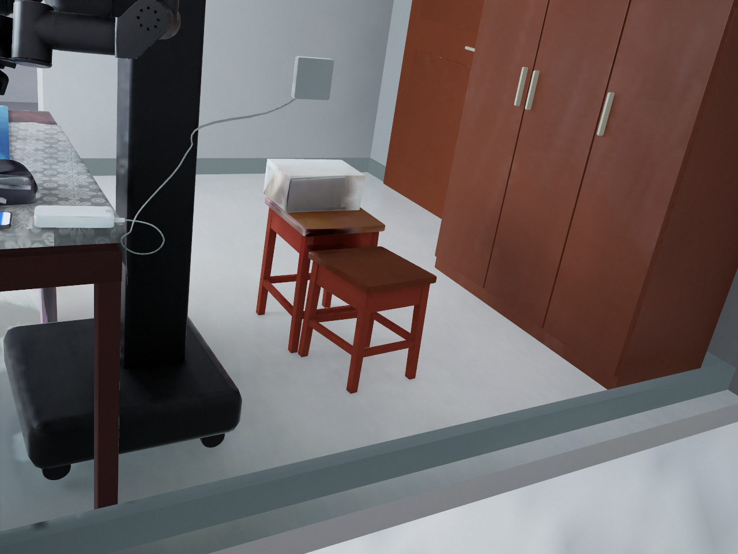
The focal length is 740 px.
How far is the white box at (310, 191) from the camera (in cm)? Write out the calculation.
Real span ≈ 37.9 cm
Edge pixels: (264, 183), (360, 200)
Span in pixels = √((360 - 264)² + (200 - 183)²) = 97 px
Depth = focal length · real span / span in pixels = 740 · 37.9 / 97 = 289.1 cm
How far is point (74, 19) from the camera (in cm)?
149.5
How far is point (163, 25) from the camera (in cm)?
146.1
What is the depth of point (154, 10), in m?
1.45
